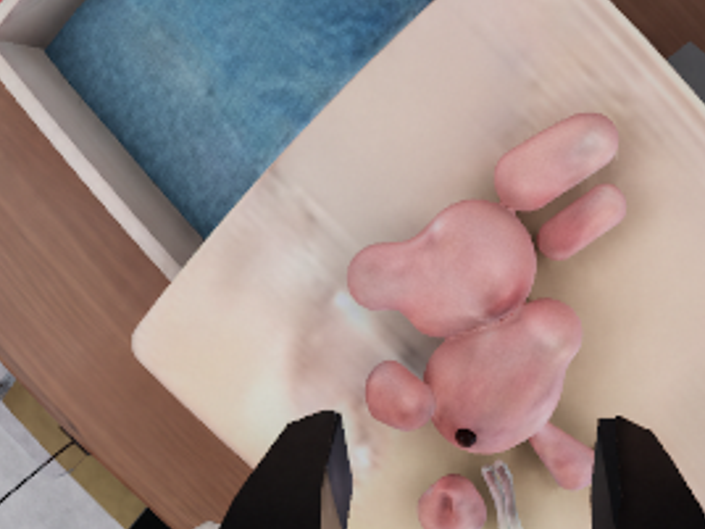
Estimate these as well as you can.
Q1. Of pixel column 69, row 53 and the pink plush toy at pixel column 456, row 280, which has the smaller depth?
A1. pink plush toy at pixel column 456, row 280

Q2. How far away from the viewer does pixel column 485, row 214 sit in centimetres?
A2. 15.6

Q3. Pixel column 61, row 248 closer than pixel column 435, row 496? Answer yes or no.
A3. No

Q4. How far into the scene is pixel column 293, row 280, counting from the camera in centimetres?
A4. 19.0

Q5. Tell me the distance between the pink plush toy at pixel column 456, row 280 and pixel column 69, row 53. I need it in centimetres.
A5. 16.7

Q6. Let me know the depth of pixel column 574, row 380. I need it in centimetres.
A6. 18.0

Q7. Compute the depth of pixel column 511, row 88 in camera coordinates. I need it in centimetres.
A7. 17.4

